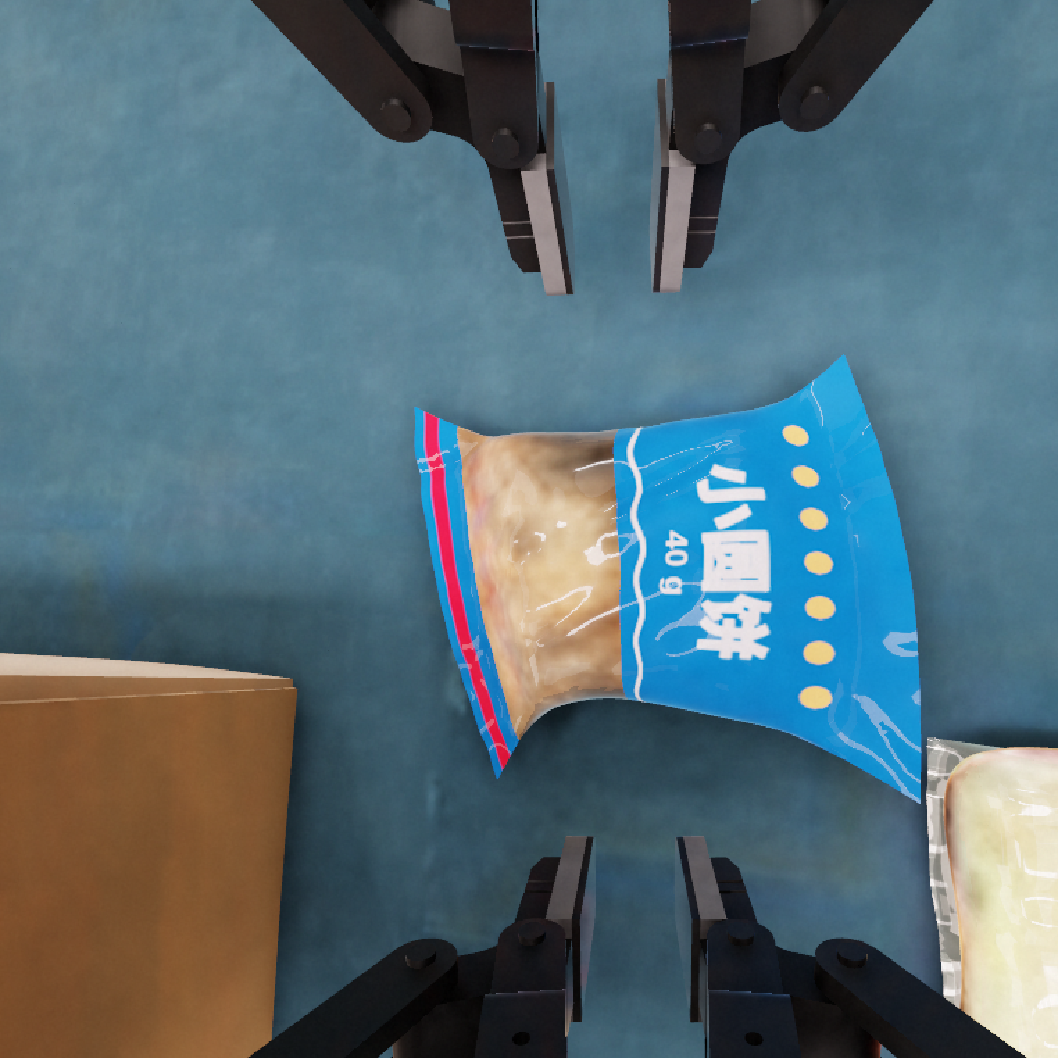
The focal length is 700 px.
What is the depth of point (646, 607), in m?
0.177
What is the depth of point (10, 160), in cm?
28.3
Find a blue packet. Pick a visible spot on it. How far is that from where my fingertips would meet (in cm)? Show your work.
Where the fingertips would meet: pixel (635, 888), depth ≈ 16.5 cm
Blue packet: pixel (597, 599), depth ≈ 18.0 cm
Ahead = object depth - fingertip depth = 18.0 - 16.5 = 1.5 cm
Right of the fingertips ≈ -0.9 cm
Down from the fingertips ≈ -6.8 cm
Total distance = √(ahead² + right² + down²) = √(1.5² + (-0.9)² + (-6.8)²) = 7.0 cm
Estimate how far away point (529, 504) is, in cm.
18.5
